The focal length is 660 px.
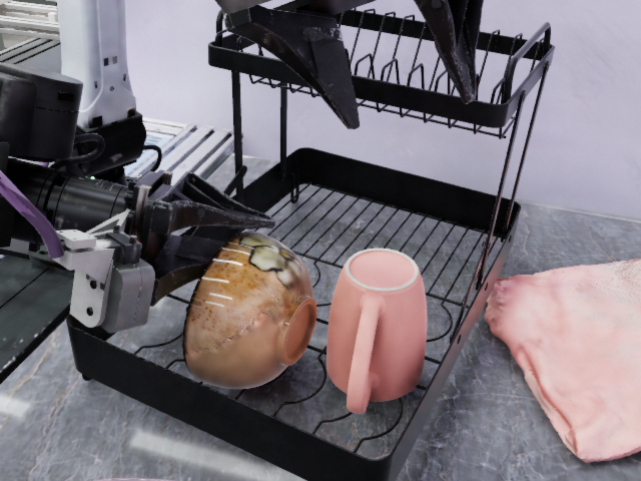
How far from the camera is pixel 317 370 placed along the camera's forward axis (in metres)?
0.60

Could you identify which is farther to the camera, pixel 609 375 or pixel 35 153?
pixel 609 375

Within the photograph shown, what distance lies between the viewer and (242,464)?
1.665 ft

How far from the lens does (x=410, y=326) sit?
19.71 inches

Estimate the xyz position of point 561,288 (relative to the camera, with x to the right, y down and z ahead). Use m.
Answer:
(0.247, 0.049, 0.675)

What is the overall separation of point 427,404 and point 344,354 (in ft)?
0.24

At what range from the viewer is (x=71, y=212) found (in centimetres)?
45.5

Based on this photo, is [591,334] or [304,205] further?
[304,205]

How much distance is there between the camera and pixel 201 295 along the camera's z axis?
1.585 feet

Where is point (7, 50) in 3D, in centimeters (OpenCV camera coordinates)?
(-63.4, -38.4, 133.0)

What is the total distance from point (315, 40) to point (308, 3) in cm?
2.5

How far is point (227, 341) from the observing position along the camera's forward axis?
48.0 cm

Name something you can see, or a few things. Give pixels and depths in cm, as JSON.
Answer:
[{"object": "brown bowl", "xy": [257, 317], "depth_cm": 48.2}, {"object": "black dish rack", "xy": [95, 361], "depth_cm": 52.5}, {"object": "pink mug", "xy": [381, 305], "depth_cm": 48.6}]

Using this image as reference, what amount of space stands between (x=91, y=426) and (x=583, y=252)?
1.874ft

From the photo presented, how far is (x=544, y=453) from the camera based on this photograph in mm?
527

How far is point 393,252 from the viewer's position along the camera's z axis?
0.53 metres

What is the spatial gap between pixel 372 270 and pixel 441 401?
14.7cm

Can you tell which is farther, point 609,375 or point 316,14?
point 609,375
